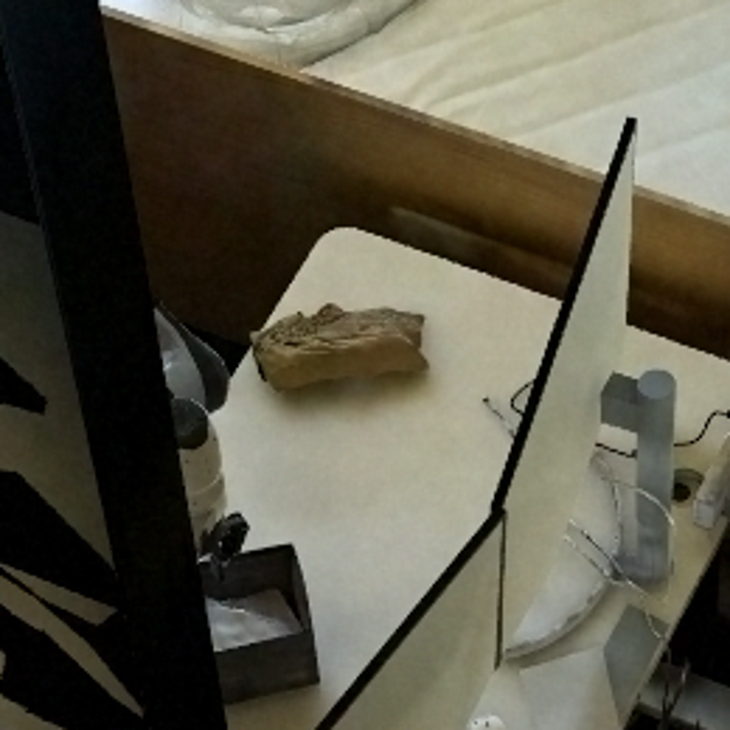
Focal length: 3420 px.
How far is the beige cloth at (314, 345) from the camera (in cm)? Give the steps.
Physical size ≈ 23.9 cm
Endpoints: (252, 355), (420, 330)
Size in the image = sqrt((420 - 252)^2 + (355 - 330)^2) = 170 px
Depth = focal length * physical size / size in the image = 3420 * 23.9 / 170 = 480.8 cm
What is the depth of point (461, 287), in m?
4.896
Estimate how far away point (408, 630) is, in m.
3.926
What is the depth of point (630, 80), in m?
5.286
